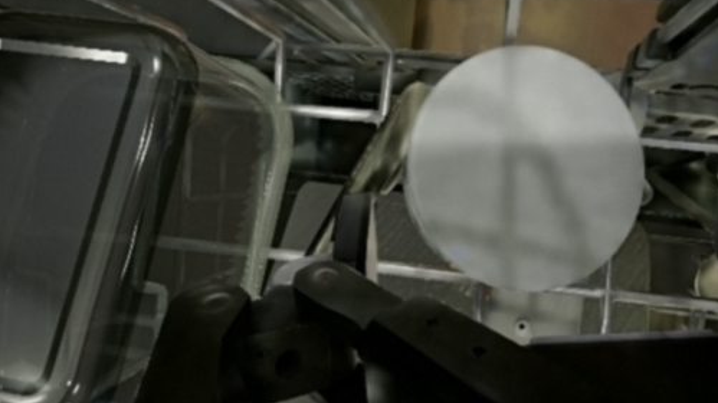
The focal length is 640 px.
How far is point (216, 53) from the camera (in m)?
0.62
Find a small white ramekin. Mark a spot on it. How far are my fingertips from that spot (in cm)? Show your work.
Where the fingertips would meet: pixel (535, 199), depth ≈ 17.4 cm
Small white ramekin: pixel (528, 128), depth ≈ 18.9 cm
Ahead = object depth - fingertip depth = 18.9 - 17.4 = 1.5 cm
Right of the fingertips ≈ 0.1 cm
Down from the fingertips ≈ -2.2 cm
Total distance = √(ahead² + right² + down²) = √(1.5² + 0.1² + (-2.2)²) = 2.7 cm
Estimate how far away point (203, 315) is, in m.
0.11
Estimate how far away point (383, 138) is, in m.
0.20
